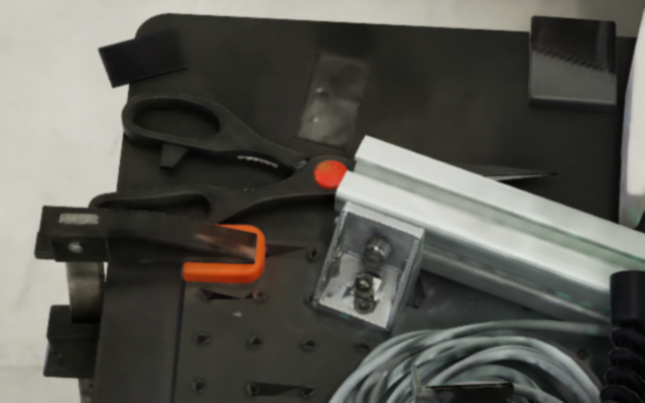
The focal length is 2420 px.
Prompt: How far does the camera sit from the coiled gray cable seen at 546,354? Answer in a sentence.
Response: The depth at the coiled gray cable seen at 546,354 is 1.11 m.

Prompt: Quick one: depth of pixel 614,159? Tell me briefly.
Response: The distance from the camera to pixel 614,159 is 1.21 m.

Prompt: Estimate the distance from the camera to the black scissors seen at 319,172. Answer in a sentence.
Response: The z-distance from the camera to the black scissors seen at 319,172 is 1.19 m.

Prompt: dist the coiled gray cable seen at 546,354 to pixel 502,84? Answer in a sentence.
Response: The Euclidean distance from the coiled gray cable seen at 546,354 to pixel 502,84 measures 0.18 m.

Prompt: How far back from the lens is pixel 433,146? Tell me briefly.
Response: The z-distance from the camera to pixel 433,146 is 1.21 m.

Prompt: Let me check the distance from the black scissors seen at 319,172 to pixel 614,159. Answer in a sentence.
Response: The black scissors seen at 319,172 and pixel 614,159 sit about 0.15 m from each other.

Prompt: Pixel 560,121: more than 3 m from the lens or not? Reply YES or NO.
Response: NO.

Prompt: Pixel 502,84 — depth? Tell me briefly.
Response: Looking through the camera, pixel 502,84 is about 1.24 m away.

